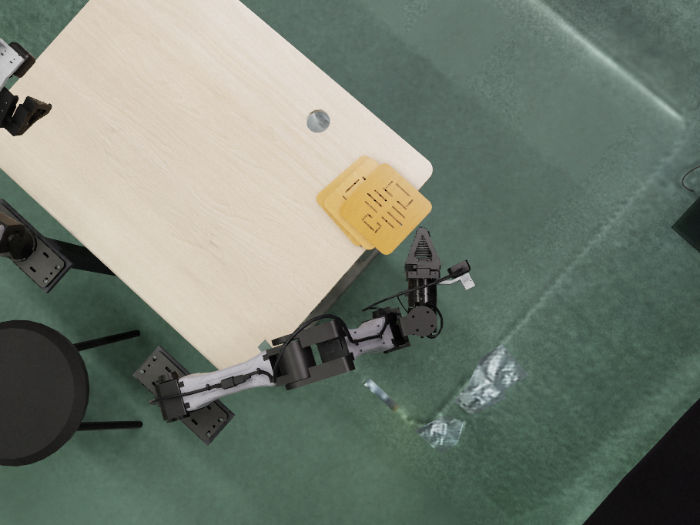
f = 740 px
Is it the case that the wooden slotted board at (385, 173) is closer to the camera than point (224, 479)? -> yes
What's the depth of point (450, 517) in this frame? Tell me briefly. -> Maybe 2.08 m.
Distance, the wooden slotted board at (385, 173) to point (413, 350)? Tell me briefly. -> I get 0.78 m.
